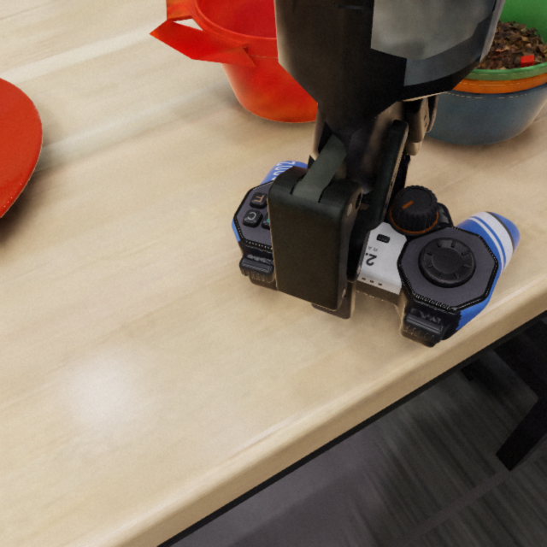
Guess how far the spot at x=298, y=463 is from the lens. Tell me briefly.
33.9 centimeters, roughly.

Could you work out the distance between the orange bowl at x=465, y=83 and the spot at x=67, y=248? Tell me briefly.
Somewhere around 26.4 centimeters.

depth of the spot at x=438, y=59
Tell me briefly.
About 15.6 centimeters from the camera.

Estimate how far the spot at x=298, y=463 lies from the spot at x=490, y=506 in the physical scene. Tell me briefly.
It comes to 101.9 centimeters.

How long would a straight line from the spot at x=438, y=59 to the spot at x=169, y=100 be? Tell me briefly.
Around 30.2 centimeters, point to point.

